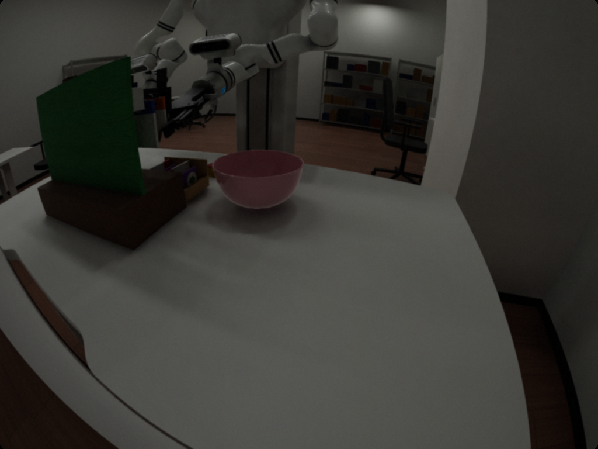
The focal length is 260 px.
Is the pink bowl at pixel x=267, y=190 more in the foreground than the spot at x=361, y=434? No
Estimate depth: the spot at x=169, y=203. Use mm. Approx. 363 mm
Guess how far the spot at x=148, y=130 is from the lens. Use mm. Approx. 304 mm
